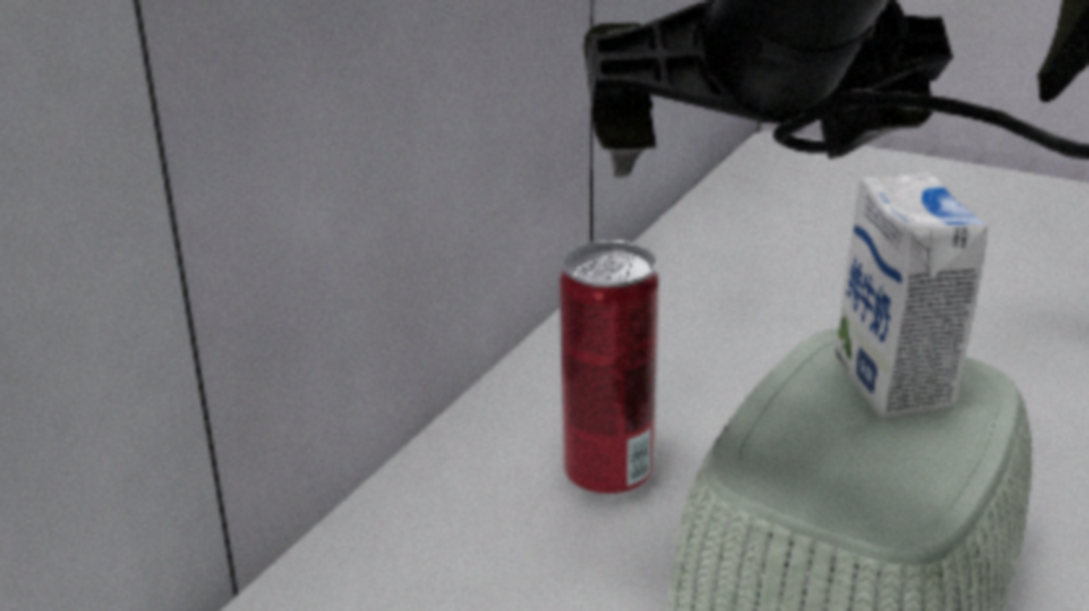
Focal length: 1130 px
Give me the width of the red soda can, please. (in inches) 2.1 inches.
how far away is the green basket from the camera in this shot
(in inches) 20.5 inches.
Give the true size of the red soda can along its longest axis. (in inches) 6.0 inches.
